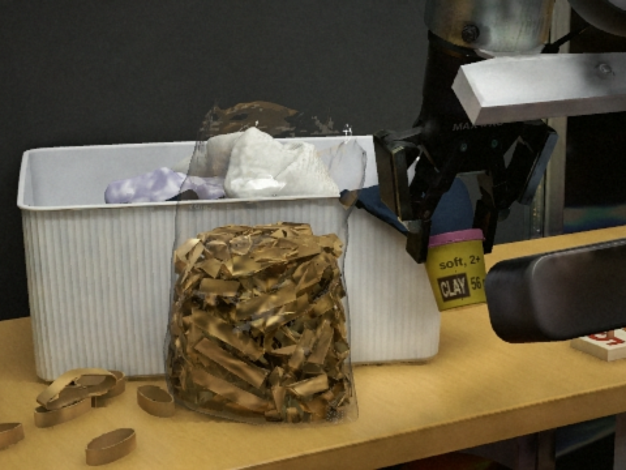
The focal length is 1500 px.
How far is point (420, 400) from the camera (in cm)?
126.9
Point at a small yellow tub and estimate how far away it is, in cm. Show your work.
Pixel: (449, 270)
Endpoints: (451, 242), (461, 310)
Apparent span = sqrt((461 - 451)^2 + (310 - 242)^2) = 69 px
Physical span ≈ 5.1 cm
Distance from the camera = focal length * physical span / apparent span = 1500 * 5.1 / 69 = 110.9 cm
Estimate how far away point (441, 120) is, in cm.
105.4
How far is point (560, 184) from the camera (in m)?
1.877
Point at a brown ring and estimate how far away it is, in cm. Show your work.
Pixel: (71, 398)
Endpoints: (36, 399), (111, 373)
Apparent span = sqrt((111 - 36)^2 + (399 - 373)^2) = 79 px
Physical span ≈ 6.8 cm
Distance from the camera = focal length * physical span / apparent span = 1500 * 6.8 / 79 = 129.1 cm
